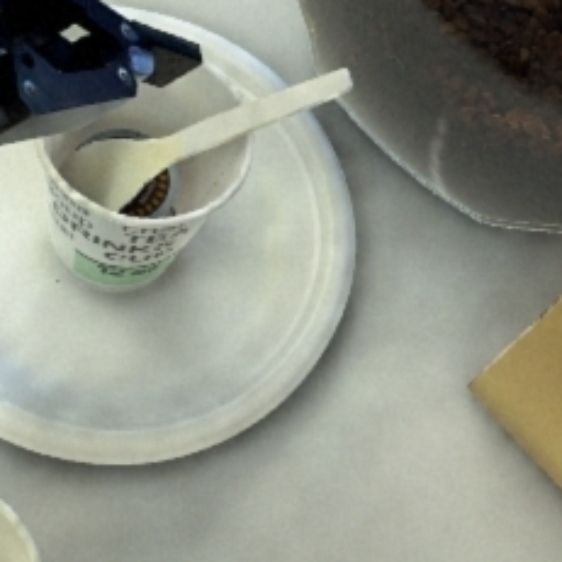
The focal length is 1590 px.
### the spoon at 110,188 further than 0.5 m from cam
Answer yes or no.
yes

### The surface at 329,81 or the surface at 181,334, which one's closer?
the surface at 329,81

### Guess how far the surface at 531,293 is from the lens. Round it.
0.80 m

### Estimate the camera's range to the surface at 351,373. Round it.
0.76 m

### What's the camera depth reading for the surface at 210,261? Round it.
0.76 m

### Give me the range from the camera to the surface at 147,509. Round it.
0.72 m

